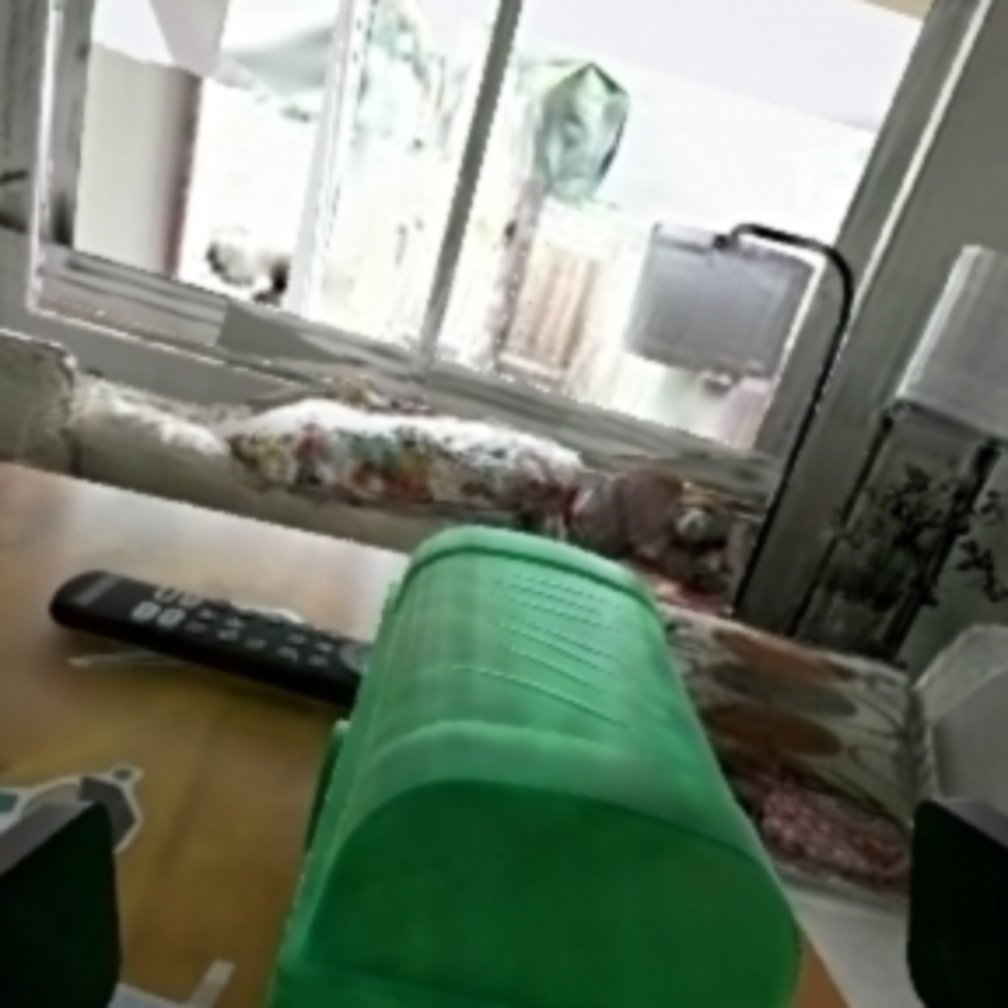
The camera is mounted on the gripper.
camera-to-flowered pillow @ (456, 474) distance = 140.2 cm
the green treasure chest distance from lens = 11.4 cm
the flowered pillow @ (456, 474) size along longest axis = 65.4 cm
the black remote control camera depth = 29.8 cm
